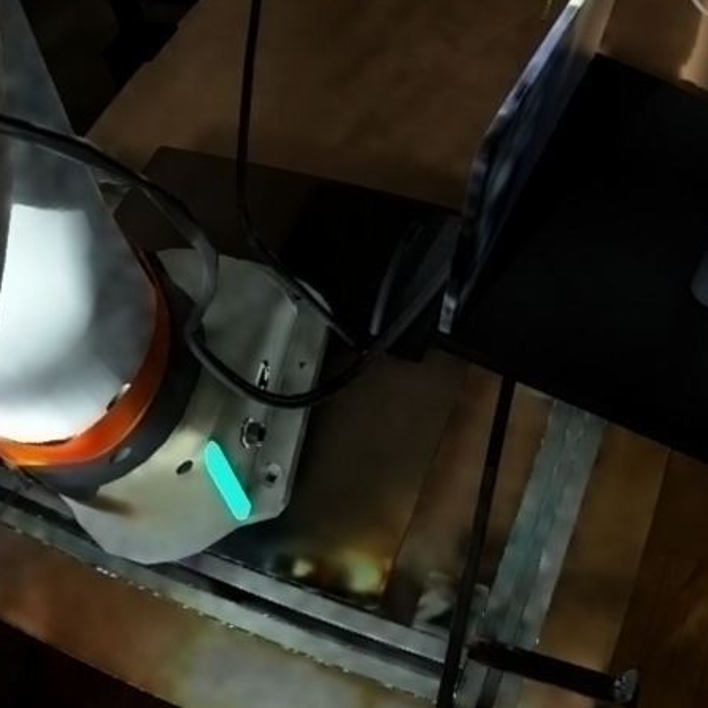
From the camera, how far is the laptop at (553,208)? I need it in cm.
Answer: 57 cm
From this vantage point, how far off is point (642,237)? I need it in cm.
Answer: 56 cm
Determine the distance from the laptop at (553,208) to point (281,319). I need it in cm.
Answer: 22 cm
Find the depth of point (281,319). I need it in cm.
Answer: 51 cm
